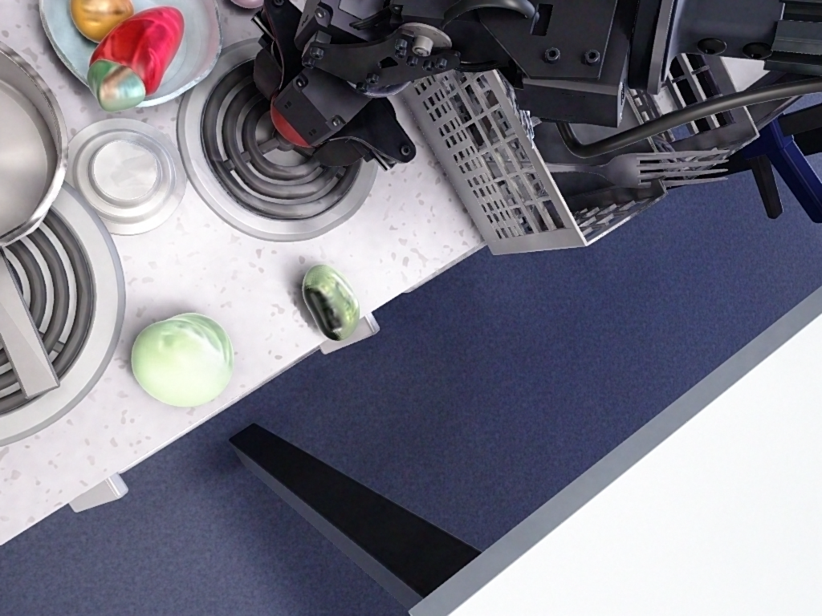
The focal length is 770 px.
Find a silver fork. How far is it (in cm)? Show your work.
Position in the image: (625, 176)
Opposite edges: (636, 153), (638, 188)
Apparent size = sqrt((638 - 636)**2 + (188 - 153)**2) = 35 px
True size ~ 2.1 cm
Distance from the camera = focal length * true size / apparent size = 770 * 2.1 / 35 = 46.2 cm
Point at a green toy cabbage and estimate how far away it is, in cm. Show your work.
Position in the image: (192, 363)
Opposite edges: (135, 377), (231, 345)
Apparent size = sqrt((231 - 135)**2 + (377 - 345)**2) = 101 px
True size ~ 5.1 cm
Distance from the camera = focal length * true size / apparent size = 770 * 5.1 / 101 = 38.9 cm
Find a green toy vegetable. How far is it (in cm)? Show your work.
Position in the image: (322, 282)
Opposite edges: (313, 266), (349, 335)
Apparent size = sqrt((349 - 313)**2 + (335 - 266)**2) = 78 px
True size ~ 4.6 cm
Distance from the camera = focal length * true size / apparent size = 770 * 4.6 / 78 = 45.4 cm
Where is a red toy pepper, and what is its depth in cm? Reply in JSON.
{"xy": [141, 63], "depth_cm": 38.3}
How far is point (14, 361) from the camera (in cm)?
35.9
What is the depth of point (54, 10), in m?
0.401
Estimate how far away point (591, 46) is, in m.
0.239
